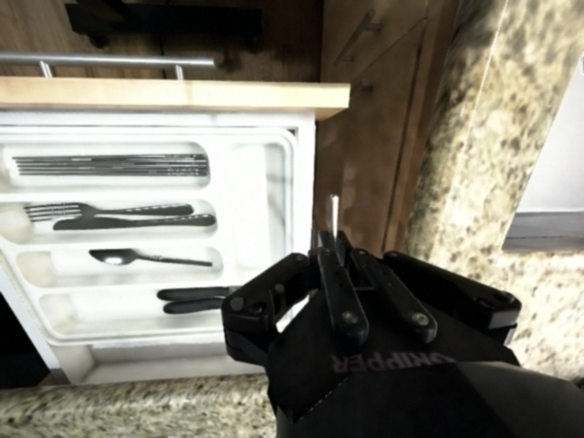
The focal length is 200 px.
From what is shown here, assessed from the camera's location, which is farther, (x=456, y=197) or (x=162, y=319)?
(x=162, y=319)

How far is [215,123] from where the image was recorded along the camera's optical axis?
213 mm

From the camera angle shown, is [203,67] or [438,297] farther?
[203,67]

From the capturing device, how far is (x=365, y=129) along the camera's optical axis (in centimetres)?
38.8

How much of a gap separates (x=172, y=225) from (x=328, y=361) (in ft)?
0.965

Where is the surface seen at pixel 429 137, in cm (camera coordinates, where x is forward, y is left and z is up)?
(19.1, -13.2, 7.8)

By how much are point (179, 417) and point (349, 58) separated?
70.7cm

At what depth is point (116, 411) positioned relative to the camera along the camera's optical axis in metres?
0.261

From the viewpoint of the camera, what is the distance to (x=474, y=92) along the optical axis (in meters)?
0.159

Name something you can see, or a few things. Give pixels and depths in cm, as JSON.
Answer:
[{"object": "spoon", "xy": [105, 257], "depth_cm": 29.3}, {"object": "table knife", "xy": [75, 225], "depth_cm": 27.8}, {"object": "white cutlery tray", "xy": [258, 192], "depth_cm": 28.2}, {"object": "steel chopstick", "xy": [16, 158], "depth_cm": 24.3}]

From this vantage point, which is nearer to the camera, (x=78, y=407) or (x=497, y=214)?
(x=497, y=214)

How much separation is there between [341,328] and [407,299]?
32 mm

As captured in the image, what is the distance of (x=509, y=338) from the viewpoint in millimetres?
82

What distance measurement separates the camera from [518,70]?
155 mm

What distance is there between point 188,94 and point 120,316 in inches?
14.58

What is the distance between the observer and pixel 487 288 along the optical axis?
0.090 meters

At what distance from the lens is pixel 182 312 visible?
0.321 metres

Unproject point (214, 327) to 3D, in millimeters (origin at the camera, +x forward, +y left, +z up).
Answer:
(319, 124, -173)
